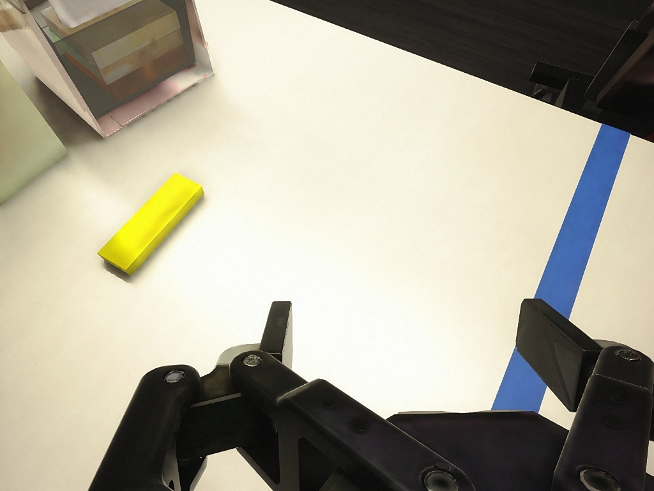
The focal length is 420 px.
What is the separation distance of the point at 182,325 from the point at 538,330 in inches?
7.85

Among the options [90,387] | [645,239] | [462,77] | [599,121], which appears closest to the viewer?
[90,387]

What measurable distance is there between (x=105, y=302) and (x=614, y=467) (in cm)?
27.1

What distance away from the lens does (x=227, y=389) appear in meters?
0.106

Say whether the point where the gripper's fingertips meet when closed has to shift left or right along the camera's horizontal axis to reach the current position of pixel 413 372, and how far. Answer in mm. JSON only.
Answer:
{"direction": "right", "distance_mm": 22}

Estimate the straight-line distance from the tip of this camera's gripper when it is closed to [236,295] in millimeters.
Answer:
133

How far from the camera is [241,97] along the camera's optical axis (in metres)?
0.365

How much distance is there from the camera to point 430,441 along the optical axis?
0.085 m

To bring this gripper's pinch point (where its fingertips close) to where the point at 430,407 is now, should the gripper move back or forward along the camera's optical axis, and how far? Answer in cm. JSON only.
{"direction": "forward", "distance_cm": 6.8}

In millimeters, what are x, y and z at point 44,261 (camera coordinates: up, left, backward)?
(-10, 188, -280)

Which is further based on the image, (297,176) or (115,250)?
(297,176)

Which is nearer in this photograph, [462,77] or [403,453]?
[403,453]

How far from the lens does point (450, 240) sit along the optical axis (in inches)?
11.58

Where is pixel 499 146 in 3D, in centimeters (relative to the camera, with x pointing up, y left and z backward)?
(8.1, -14.1, -34.2)

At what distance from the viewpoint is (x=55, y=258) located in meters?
0.281

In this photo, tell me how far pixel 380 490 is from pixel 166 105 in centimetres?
36.1

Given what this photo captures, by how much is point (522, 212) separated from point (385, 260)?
111 mm

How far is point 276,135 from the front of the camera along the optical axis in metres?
0.343

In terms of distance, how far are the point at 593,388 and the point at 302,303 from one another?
0.627ft

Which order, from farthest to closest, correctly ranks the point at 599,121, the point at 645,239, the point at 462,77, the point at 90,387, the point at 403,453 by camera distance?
1. the point at 599,121
2. the point at 462,77
3. the point at 645,239
4. the point at 90,387
5. the point at 403,453

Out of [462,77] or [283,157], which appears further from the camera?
[462,77]

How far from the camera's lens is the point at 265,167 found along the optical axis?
325mm

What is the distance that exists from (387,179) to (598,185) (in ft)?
0.531

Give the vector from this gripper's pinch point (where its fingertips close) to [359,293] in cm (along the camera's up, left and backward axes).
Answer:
(-0.6, 0.8, -10.3)

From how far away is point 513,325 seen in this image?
0.263 m

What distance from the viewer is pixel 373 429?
0.079m

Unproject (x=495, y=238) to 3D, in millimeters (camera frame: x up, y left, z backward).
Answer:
(5, -118, -296)
